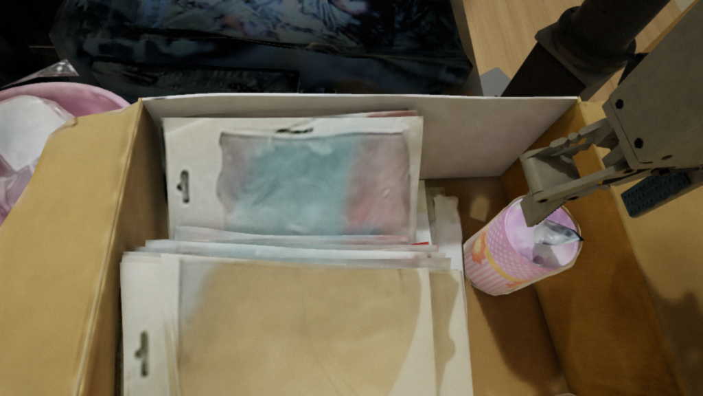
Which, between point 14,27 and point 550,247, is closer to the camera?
point 550,247

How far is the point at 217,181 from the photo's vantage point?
0.32 meters

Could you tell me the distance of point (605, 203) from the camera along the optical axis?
330 millimetres

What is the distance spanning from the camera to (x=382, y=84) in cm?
50.8

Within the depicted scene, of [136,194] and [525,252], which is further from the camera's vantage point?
[525,252]

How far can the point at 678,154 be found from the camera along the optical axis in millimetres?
174

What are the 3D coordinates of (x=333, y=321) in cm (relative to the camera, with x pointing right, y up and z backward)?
(-1.3, -8.7, -26.9)

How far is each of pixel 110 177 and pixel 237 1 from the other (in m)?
0.32

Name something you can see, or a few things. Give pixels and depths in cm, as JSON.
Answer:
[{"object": "flat rectangular package", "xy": [362, 335], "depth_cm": 26.9}]

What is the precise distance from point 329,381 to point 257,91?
0.33 meters

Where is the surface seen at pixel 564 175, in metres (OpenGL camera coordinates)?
(0.125, 0.013, -0.224)

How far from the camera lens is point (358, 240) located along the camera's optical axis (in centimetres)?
32.7

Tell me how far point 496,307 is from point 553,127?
200 mm

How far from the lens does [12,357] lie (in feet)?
0.75

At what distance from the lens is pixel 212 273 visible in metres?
0.27

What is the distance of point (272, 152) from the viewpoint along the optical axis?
32.6 centimetres

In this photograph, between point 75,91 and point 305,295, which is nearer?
point 305,295

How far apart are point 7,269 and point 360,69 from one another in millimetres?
397
